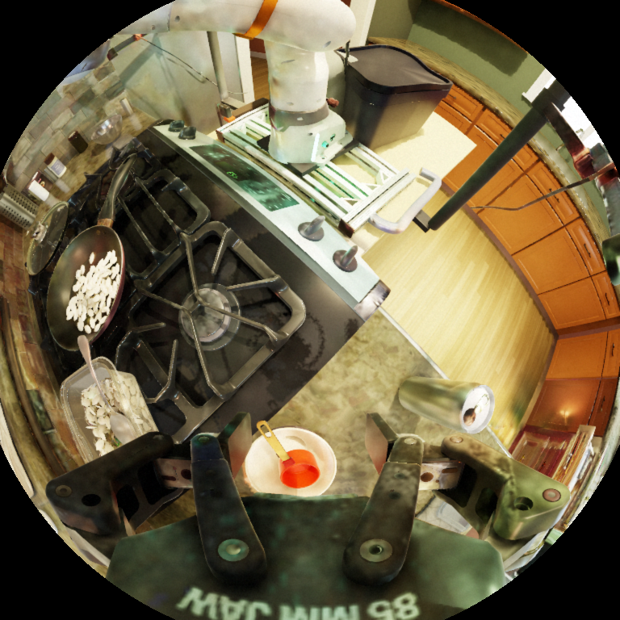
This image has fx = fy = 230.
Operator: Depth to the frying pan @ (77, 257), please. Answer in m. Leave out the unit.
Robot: 0.256
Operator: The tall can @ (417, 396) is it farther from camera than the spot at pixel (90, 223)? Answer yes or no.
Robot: no
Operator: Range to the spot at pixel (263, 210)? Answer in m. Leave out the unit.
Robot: 0.371
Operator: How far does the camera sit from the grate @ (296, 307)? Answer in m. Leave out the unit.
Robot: 0.316
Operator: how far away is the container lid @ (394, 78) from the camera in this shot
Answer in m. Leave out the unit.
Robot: 0.328
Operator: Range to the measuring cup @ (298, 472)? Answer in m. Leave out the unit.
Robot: 0.278
